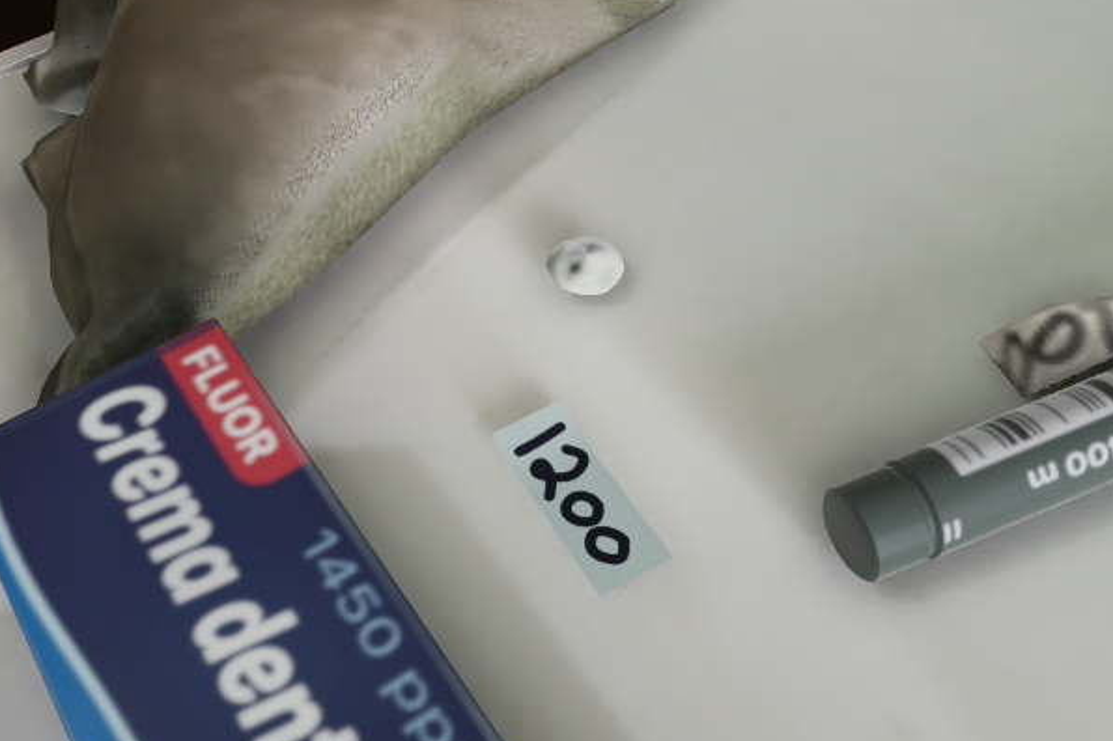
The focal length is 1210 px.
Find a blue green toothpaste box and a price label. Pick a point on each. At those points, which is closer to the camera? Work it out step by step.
Blue green toothpaste box: pixel (236, 661), depth: about 13.7 cm
Price label: pixel (559, 460), depth: about 19.0 cm
Depths: 13.7 < 19.0
Closer to the camera: blue green toothpaste box
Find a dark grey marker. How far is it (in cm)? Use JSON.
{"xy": [996, 488], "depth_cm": 16.7}
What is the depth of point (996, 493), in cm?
16.6
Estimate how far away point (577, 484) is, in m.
0.19
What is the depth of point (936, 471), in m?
0.17
